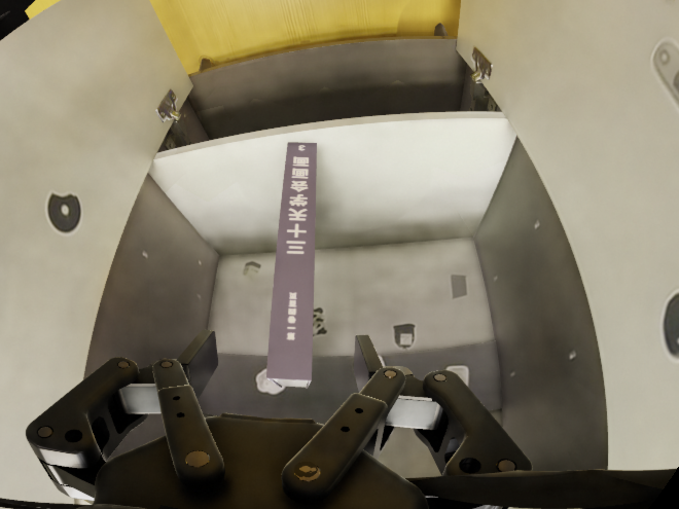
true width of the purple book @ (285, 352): 3.6 cm
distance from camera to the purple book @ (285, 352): 22.5 cm
